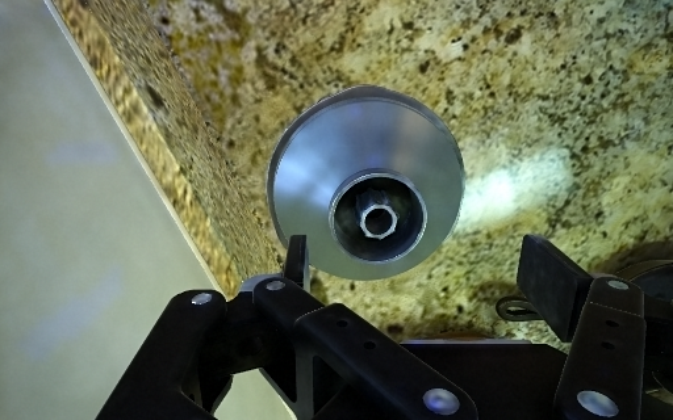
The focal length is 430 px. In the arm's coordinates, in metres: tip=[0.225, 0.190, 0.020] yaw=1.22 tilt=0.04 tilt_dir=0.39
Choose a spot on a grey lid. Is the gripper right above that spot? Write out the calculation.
Grey lid: pixel (342, 180)
Spot straight below the gripper: (379, 177)
Gap right in the picture ≈ -0.024 m
Gap up in the picture ≈ 0.003 m
Picture right, in the arm's axes = (cos(yaw), sin(yaw)) = (cos(1.22), sin(1.22)) = (0.344, 0.939)
Picture up, in the arm's axes = (-sin(yaw), cos(yaw)) = (-0.939, 0.344)
Move = gap right × picture right + gap up × picture up = -0.024 × (0.344, 0.939) + 0.003 × (-0.939, 0.344) = (-0.011, -0.022) m
Goal = tip + move = (0.225, 0.190) + (-0.011, -0.022) = (0.214, 0.168) m
Length of the move = √((-0.011)² + (-0.022)²) = 0.025 m
Lined up (within 0.02 m)? 0.025 ≥ 0.02, so no
